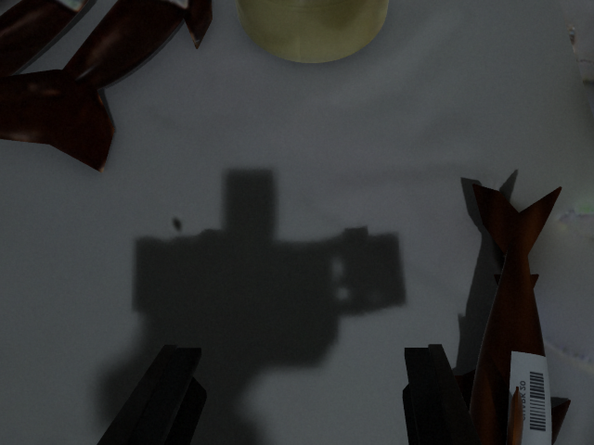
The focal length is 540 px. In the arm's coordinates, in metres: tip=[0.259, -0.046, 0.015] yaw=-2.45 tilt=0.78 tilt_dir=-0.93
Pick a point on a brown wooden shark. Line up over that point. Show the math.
Brown wooden shark: at (513, 334)
Spot straight below the gripper: (310, 391)
Gap right in the image ~ 0.095 m
Gap up in the image ~ 0.022 m
Image right, in the arm's axes = (cos(yaw), sin(yaw)) = (cos(-2.45), sin(-2.45)) = (-0.770, -0.638)
Image up, in the arm's axes = (-sin(yaw), cos(yaw)) = (0.638, -0.770)
Move = gap right * image right + gap up * image up = 0.095 * (-0.770, -0.638) + 0.022 * (0.638, -0.770) = (-0.059, -0.078) m
Goal = tip + move = (0.259, -0.046) + (-0.059, -0.078) = (0.200, -0.124) m
Length of the move = sqrt((-0.059)**2 + (-0.078)**2) = 0.098 m
Lined up to begin with (within 0.02 m)? 0.098 >= 0.02, so no
